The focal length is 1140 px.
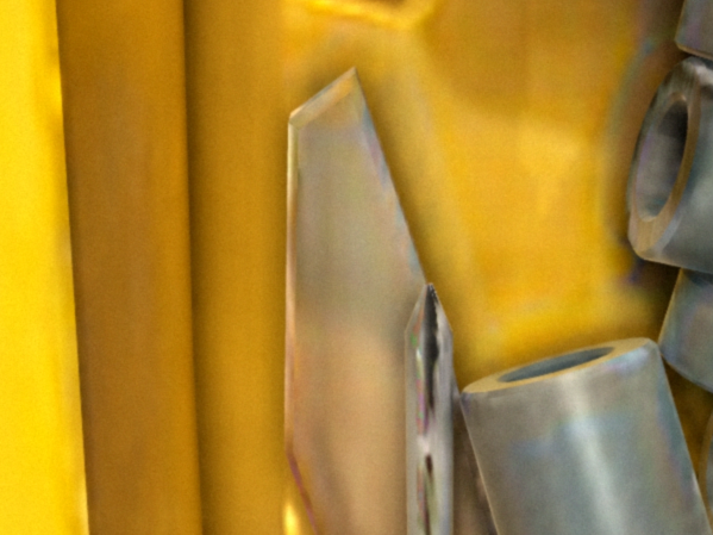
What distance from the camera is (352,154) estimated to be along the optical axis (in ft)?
0.352

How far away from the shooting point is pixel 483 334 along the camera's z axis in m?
0.121

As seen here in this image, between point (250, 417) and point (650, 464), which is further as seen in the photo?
point (250, 417)

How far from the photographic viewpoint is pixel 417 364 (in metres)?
0.109

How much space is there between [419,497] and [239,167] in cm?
3.8

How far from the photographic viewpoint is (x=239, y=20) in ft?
0.362

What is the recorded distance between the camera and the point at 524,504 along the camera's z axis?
105mm

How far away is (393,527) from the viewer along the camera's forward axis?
120mm

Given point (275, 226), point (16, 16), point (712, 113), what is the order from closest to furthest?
point (16, 16), point (712, 113), point (275, 226)

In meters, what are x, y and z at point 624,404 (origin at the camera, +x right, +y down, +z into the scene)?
(0.024, 0.012, 0.102)

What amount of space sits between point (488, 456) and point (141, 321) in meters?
0.036

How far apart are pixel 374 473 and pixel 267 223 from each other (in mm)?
28

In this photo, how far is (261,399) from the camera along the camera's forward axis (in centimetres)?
12.3

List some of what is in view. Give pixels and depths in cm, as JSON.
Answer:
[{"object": "thin pointed metal rod", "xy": [427, 443], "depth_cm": 11.1}]

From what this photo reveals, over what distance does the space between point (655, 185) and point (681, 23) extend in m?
0.016

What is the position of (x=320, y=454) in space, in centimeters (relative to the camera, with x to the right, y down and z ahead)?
(-0.4, 1.9, 11.7)

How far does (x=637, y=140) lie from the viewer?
11.3cm

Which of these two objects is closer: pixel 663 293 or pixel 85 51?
pixel 85 51
